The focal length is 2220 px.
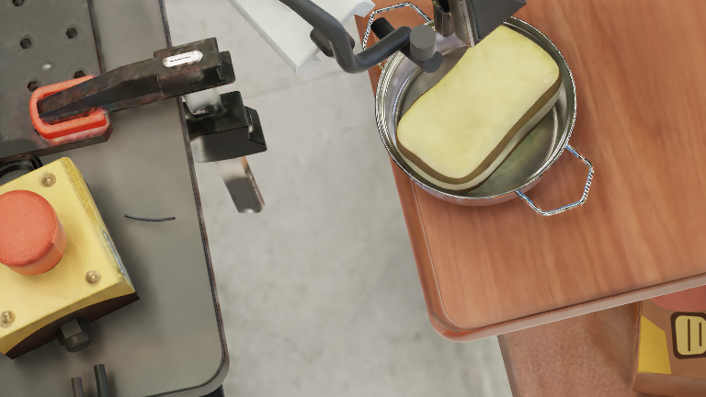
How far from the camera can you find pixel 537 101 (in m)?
1.085

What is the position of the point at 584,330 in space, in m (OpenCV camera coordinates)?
(0.188, 0.107, 1.807)

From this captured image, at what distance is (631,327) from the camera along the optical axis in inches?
71.05

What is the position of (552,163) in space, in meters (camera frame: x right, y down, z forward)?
(0.097, -0.017, 1.084)

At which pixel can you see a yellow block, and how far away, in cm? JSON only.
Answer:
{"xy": [461, 123], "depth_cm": 107.2}

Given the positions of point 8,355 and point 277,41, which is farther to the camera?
point 8,355

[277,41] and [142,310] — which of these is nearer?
[277,41]

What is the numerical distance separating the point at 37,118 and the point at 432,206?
8.63 inches

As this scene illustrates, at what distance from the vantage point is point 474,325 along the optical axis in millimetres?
1096

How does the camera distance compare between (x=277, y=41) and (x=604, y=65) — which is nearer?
(x=277, y=41)

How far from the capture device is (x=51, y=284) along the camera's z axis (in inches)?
43.65

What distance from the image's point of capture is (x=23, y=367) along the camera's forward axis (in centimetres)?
115.6

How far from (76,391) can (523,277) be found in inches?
9.21

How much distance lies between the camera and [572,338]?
1.805 metres

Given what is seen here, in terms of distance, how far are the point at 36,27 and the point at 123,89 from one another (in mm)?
74

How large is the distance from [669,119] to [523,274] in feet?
0.359

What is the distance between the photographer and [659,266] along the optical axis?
109.8 centimetres

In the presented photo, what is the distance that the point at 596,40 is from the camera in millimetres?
1137
